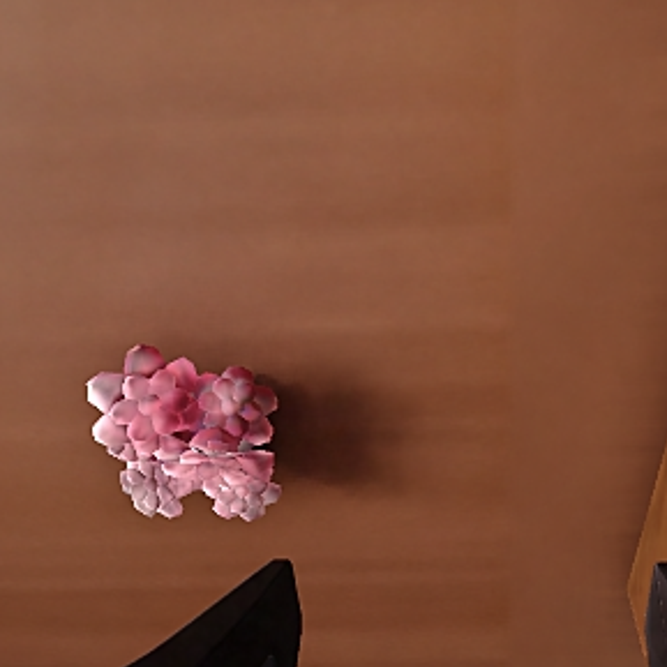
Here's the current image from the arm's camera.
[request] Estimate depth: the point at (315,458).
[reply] Roughly 211mm from the viewpoint.
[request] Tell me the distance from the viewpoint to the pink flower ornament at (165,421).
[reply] Estimated at 180mm.
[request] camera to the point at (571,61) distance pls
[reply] Somewhere near 158mm.
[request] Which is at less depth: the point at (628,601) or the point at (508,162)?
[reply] The point at (508,162), I think.
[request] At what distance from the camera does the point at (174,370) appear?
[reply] Approximately 180mm.
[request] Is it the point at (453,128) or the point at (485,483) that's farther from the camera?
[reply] Probably the point at (485,483).
